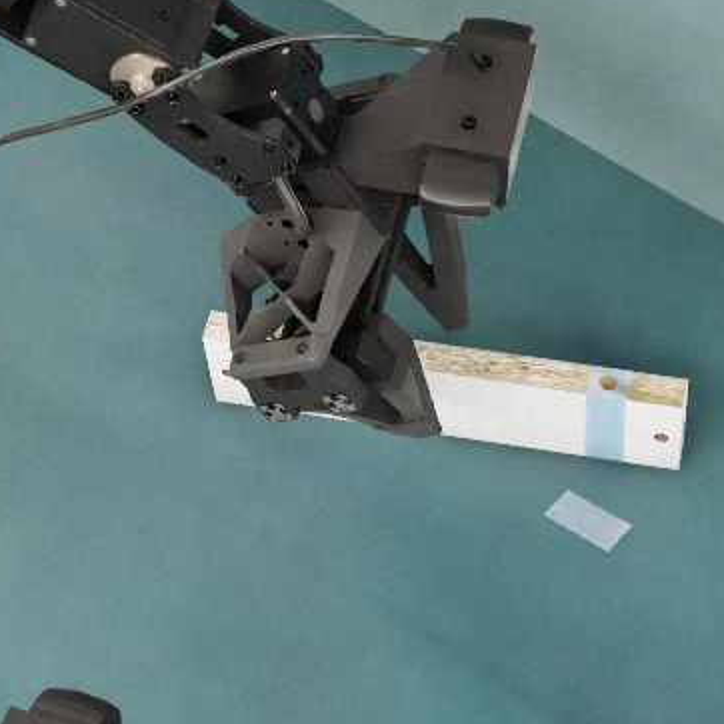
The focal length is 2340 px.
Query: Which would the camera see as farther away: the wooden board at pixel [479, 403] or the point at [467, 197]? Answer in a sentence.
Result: The wooden board at pixel [479, 403] is farther.
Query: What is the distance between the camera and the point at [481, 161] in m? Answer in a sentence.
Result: The depth is 0.842 m.
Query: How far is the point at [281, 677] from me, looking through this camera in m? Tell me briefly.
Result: About 1.027 m.
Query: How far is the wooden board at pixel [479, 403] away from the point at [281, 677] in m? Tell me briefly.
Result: Roughly 0.152 m in a straight line.
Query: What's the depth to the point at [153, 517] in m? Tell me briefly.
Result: Depth: 1.076 m.
